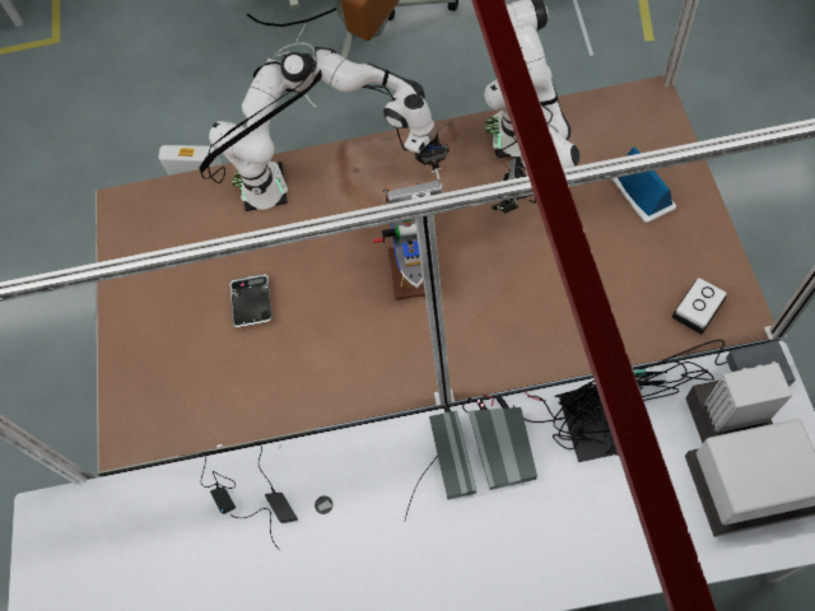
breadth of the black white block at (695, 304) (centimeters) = 12
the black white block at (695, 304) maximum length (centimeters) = 17
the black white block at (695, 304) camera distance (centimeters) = 291
